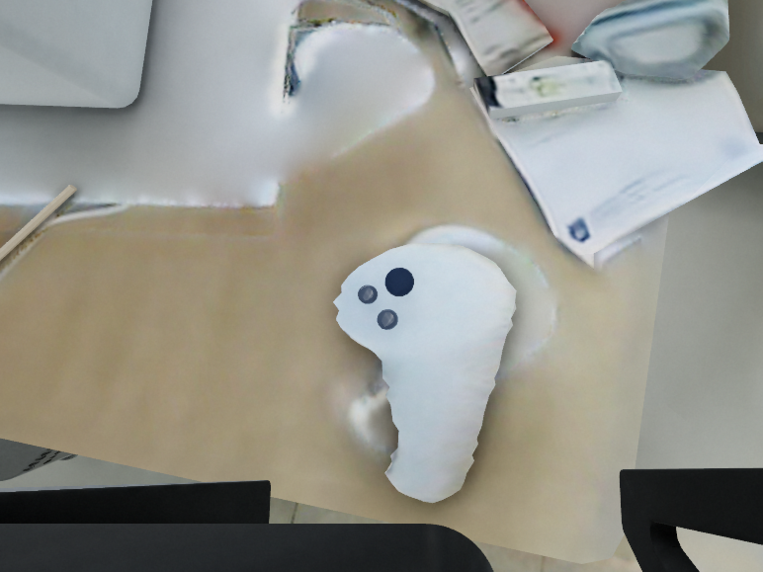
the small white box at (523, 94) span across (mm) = 24
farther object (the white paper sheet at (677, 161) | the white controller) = white paper sheet
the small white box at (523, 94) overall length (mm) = 81
